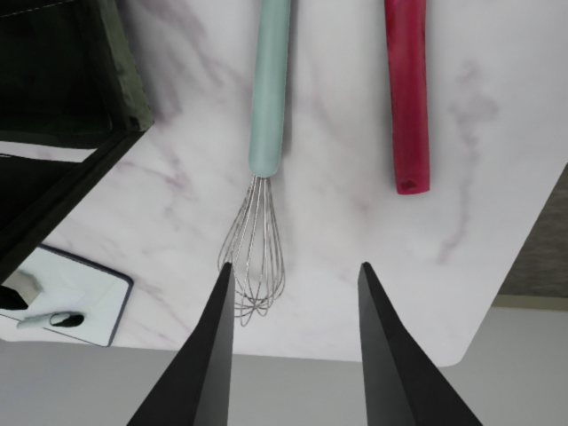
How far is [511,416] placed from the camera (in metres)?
1.039

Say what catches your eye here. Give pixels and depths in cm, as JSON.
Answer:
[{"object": "utensil", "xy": [413, 82], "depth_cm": 17.0}, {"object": "whisk", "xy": [271, 45], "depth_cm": 16.4}, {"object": "whiteboard marker", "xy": [25, 324], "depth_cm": 43.8}]

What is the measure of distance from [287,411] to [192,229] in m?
1.064

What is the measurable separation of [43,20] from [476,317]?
440mm

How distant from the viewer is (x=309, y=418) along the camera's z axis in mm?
1077

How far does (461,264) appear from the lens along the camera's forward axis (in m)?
0.283

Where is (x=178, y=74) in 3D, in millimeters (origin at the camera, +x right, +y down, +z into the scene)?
(-68, -89, 199)

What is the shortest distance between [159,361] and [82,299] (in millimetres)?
1031

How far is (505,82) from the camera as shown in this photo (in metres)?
0.180

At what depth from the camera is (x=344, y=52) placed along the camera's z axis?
0.179m

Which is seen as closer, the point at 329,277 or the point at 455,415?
the point at 455,415

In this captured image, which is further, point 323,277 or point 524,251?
point 524,251

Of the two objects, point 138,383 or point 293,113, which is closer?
point 293,113

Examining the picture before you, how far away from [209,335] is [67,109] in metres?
0.208

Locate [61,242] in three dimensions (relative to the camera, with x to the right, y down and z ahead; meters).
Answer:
(-0.239, 0.032, 0.332)

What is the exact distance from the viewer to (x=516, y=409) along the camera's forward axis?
105.3cm

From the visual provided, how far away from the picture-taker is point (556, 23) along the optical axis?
0.521 ft

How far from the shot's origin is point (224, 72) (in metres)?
0.195
